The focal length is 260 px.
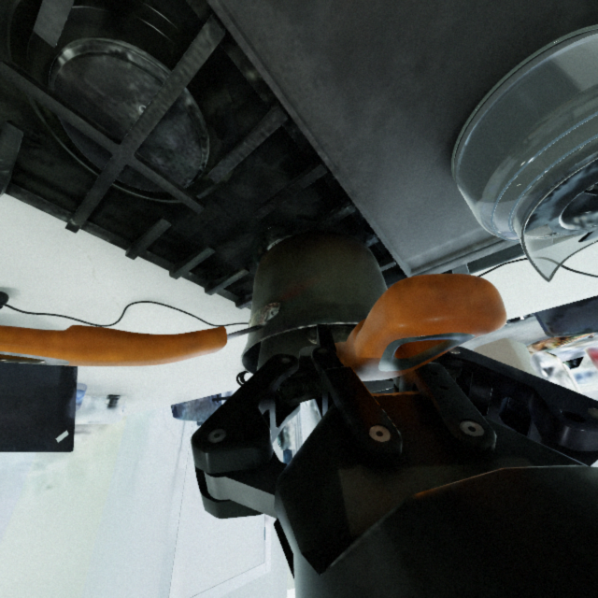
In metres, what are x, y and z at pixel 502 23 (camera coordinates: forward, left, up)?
(0.164, -0.129, 0.174)

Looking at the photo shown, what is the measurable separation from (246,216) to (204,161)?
0.294 feet

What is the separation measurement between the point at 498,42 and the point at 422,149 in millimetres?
72

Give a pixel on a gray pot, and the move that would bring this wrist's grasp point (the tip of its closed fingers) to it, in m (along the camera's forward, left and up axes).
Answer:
(290, 269), offset (0.094, 0.041, 0.056)

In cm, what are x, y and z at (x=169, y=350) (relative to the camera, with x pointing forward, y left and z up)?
(17.9, 8.9, -3.6)

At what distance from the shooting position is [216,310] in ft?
1.658

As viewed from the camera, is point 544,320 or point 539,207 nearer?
point 539,207

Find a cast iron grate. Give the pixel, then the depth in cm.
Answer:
[184,76], 17.4 cm

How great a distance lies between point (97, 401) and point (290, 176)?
1.168 meters

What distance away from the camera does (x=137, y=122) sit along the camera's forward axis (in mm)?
196

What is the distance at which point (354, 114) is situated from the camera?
0.203 m

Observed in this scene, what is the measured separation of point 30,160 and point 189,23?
0.204 meters

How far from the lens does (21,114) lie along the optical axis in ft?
0.756

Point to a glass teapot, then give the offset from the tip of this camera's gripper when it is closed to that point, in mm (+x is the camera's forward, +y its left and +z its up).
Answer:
(527, 135), offset (-12, -109, 127)

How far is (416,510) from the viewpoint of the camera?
0.039m

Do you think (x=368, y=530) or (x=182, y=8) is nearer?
(x=368, y=530)

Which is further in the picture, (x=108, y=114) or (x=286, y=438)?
(x=286, y=438)

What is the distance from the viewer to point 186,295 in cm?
45.4

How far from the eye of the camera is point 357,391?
0.089 meters

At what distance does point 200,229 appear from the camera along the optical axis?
0.354 metres
